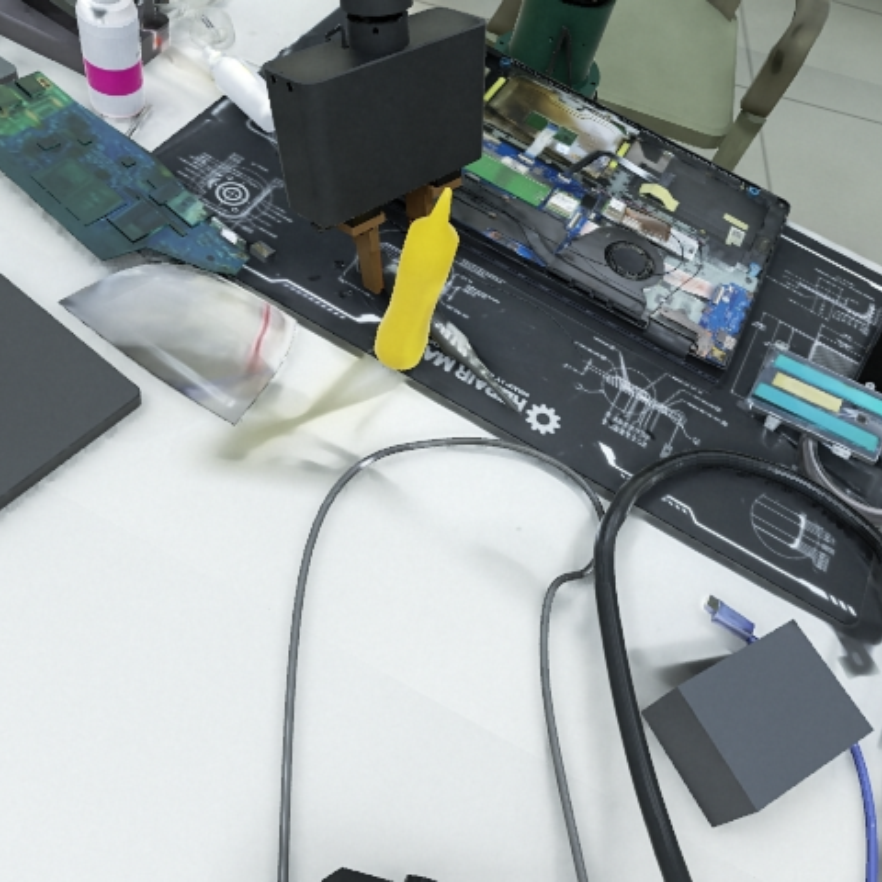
Operator: Longest visible extent of the dark grey box @ (741, 767)? A rough figure will do.
Robot: About 4 inches.
Operator: Camera-to-circuit board @ (70, 151) range? A rough figure will do.
Robot: About 24 inches.
Operator: From the camera, how far is the zip bag? A rough figure will do.
Robot: About 22 inches.
